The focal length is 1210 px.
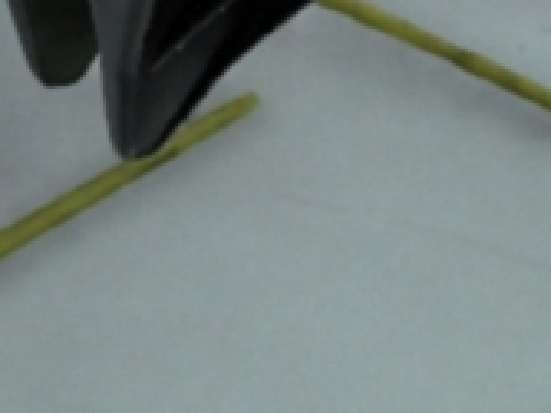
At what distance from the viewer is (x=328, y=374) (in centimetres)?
26.6

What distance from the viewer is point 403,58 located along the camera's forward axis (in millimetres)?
336

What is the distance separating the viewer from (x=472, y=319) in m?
0.283

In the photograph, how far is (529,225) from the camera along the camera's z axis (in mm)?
305

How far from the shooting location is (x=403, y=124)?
319 mm

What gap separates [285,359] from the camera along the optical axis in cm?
26.6

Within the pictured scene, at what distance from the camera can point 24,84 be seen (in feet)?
0.989

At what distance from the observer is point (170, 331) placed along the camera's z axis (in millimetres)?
265

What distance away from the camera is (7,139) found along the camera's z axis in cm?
28.9
